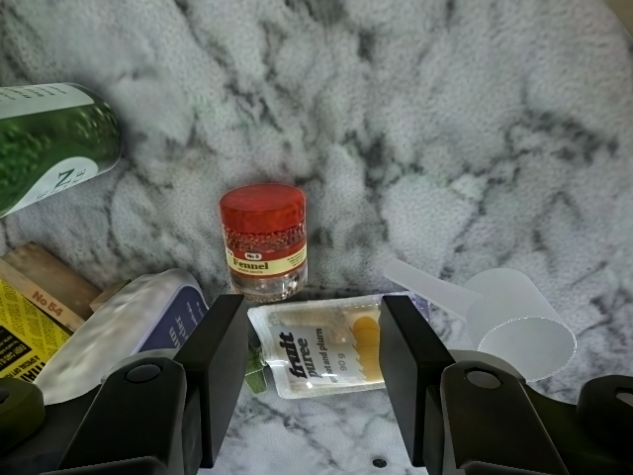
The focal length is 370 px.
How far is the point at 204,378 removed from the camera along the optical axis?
64 millimetres

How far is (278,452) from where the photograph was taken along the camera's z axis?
316 mm

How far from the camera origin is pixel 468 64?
6.82 inches

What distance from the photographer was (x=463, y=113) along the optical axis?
0.183m

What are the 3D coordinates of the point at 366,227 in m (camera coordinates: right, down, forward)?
(0.029, -0.006, 0.215)

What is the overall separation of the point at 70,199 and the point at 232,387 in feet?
0.670

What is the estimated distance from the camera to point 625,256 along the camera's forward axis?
0.677 ft

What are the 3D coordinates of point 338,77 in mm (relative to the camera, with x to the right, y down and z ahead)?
(11, -78, 182)

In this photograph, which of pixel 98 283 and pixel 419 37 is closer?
pixel 419 37

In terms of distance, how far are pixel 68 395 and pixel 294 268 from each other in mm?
109

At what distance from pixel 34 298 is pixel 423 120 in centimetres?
25.3

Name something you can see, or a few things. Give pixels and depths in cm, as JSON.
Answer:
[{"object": "small jar", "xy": [266, 263], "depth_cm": 18.2}, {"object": "white plastic scoop", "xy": [494, 299], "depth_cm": 19.2}]

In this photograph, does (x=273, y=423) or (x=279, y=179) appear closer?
(x=279, y=179)

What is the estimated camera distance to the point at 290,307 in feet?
0.759

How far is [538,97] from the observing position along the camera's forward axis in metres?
0.176

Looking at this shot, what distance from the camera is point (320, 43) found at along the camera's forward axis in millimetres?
176

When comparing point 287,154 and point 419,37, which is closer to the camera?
point 419,37

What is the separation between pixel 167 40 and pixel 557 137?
198 mm
